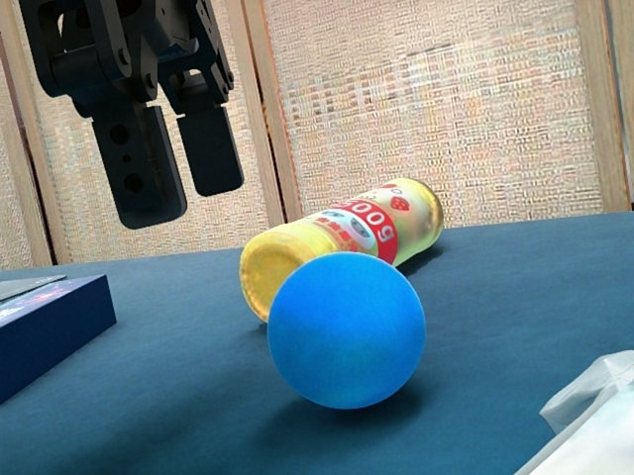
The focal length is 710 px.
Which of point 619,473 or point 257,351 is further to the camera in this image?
point 257,351

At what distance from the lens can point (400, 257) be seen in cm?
49.3

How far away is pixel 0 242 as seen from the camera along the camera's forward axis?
1.217 metres

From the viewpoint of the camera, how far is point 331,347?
0.255m

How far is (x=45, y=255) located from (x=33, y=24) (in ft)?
3.799

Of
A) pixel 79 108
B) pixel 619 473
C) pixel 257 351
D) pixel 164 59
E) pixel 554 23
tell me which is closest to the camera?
pixel 619 473

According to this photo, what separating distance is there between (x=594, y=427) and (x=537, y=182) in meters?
0.750

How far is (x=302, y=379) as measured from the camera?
26.5 centimetres

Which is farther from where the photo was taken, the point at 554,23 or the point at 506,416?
the point at 554,23

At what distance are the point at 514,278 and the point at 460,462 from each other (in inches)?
8.73

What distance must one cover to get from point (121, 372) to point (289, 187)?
68.5 cm

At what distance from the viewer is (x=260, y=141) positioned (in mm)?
1077

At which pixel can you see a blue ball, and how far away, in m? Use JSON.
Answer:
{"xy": [366, 326], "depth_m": 0.256}

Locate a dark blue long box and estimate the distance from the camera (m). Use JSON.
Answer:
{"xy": [82, 307], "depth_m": 0.487}

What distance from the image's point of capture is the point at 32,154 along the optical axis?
128.0cm

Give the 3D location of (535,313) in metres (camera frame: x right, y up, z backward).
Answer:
(0.110, -0.038, -0.358)

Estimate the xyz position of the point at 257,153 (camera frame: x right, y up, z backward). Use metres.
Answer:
(-0.092, 0.128, -1.084)

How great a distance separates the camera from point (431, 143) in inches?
36.56

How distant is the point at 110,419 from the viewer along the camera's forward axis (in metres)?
0.332
